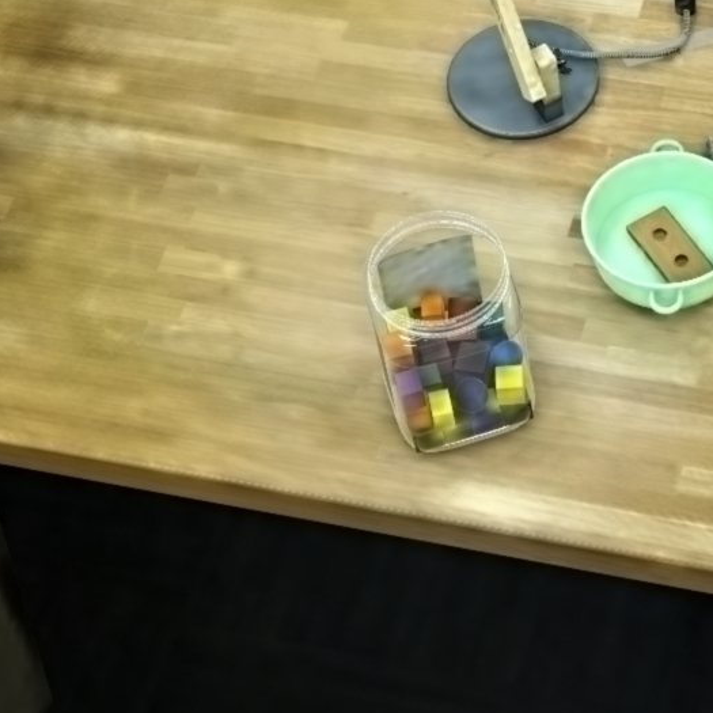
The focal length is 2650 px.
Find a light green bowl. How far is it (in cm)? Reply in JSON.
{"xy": [696, 184], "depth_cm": 247.3}
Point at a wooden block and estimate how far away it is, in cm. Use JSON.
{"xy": [647, 230], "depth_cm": 245.4}
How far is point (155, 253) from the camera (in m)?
2.476
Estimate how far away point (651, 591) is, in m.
3.078
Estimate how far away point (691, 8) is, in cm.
263.1
